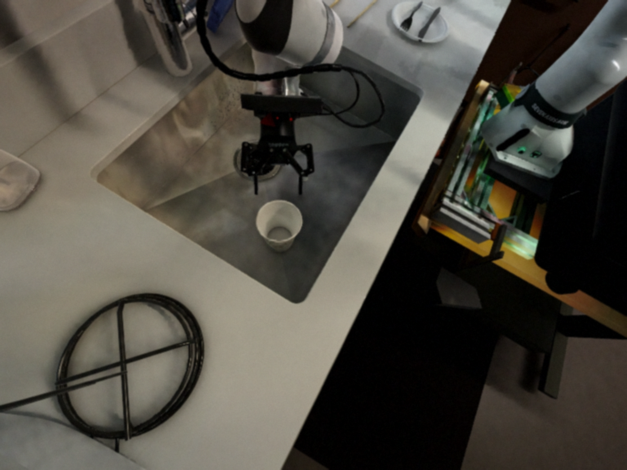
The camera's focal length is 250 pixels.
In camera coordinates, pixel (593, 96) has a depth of 494 mm.
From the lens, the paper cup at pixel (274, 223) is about 580 mm away.
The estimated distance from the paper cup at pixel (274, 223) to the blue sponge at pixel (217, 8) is 445 mm.
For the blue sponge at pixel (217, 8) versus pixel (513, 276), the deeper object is pixel (513, 276).
